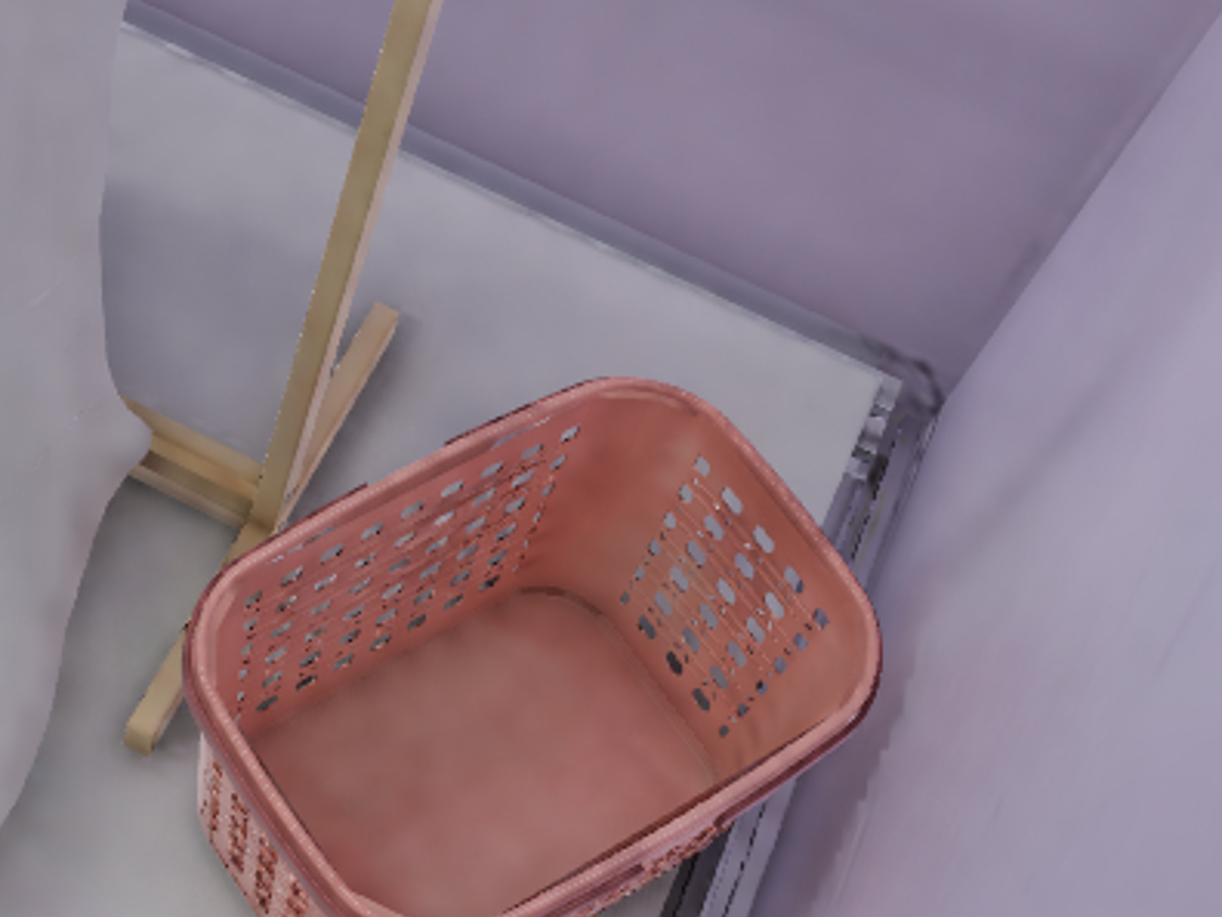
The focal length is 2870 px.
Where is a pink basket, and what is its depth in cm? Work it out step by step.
Position in the image: (405, 832)
Edge pixels: (219, 857), (799, 500)
Apparent span = sqrt((799 - 219)^2 + (857 - 500)^2) = 681 px
Physical span ≈ 30.7 cm
Distance = focal length * physical span / apparent span = 2870 * 30.7 / 681 = 129.4 cm
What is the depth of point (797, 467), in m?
1.510
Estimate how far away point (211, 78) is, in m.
1.588
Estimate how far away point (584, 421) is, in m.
1.325
